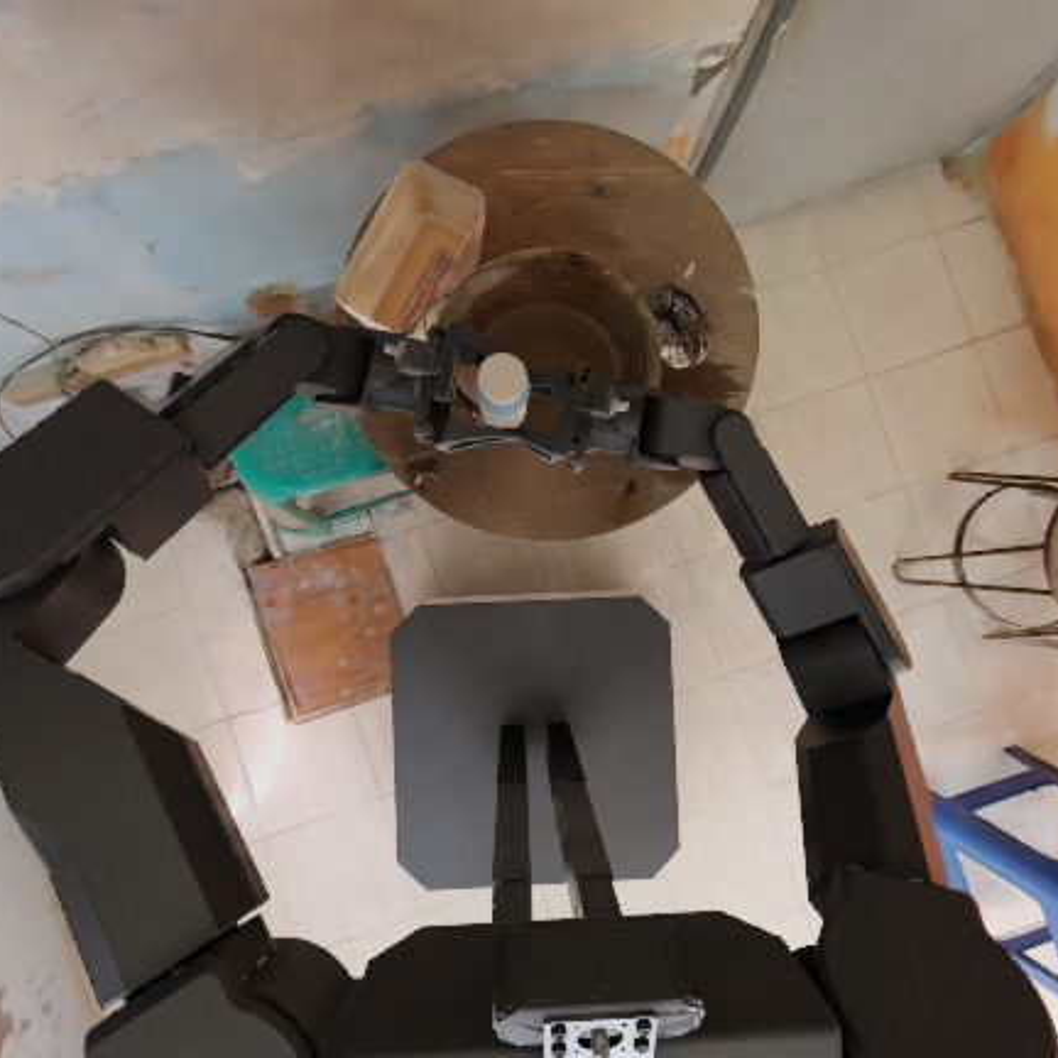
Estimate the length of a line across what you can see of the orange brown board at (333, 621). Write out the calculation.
Actual size ≈ 38.3 cm
Edges: (311, 551), (357, 697)
Apparent size = sqrt((357 - 311)^2 + (697 - 551)^2) = 153 px
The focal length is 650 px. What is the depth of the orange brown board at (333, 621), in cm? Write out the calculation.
Depth = focal length * actual size / apparent size = 650 * 38.3 / 153 = 162.7 cm
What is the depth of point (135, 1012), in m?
0.35
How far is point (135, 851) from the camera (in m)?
0.38
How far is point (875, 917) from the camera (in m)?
0.40
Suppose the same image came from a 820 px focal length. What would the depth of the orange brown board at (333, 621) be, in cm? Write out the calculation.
Depth = focal length * actual size / apparent size = 820 * 38.3 / 153 = 205.3 cm
